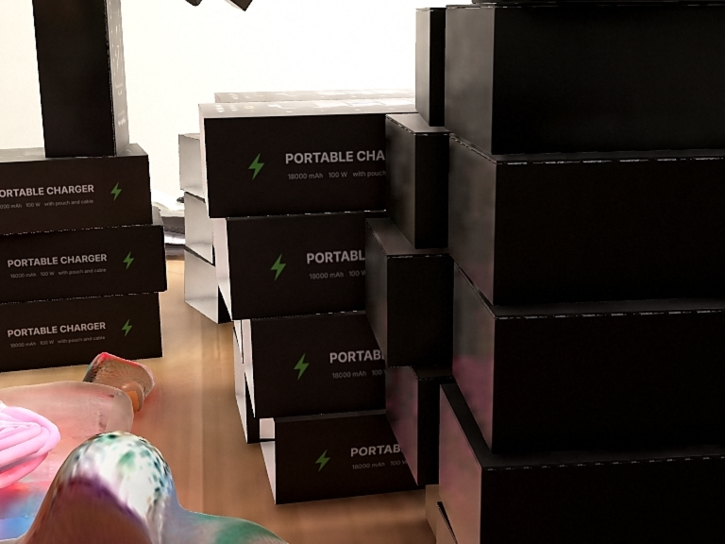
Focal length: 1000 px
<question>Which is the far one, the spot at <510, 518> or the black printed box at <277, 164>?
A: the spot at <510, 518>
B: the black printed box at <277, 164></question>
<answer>B</answer>
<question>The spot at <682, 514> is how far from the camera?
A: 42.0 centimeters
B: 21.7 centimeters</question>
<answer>A</answer>
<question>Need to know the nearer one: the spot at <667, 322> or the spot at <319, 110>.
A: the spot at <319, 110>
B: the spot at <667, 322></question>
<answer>B</answer>
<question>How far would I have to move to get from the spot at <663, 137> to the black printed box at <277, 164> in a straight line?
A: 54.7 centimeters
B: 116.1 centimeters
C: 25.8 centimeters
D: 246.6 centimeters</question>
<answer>C</answer>
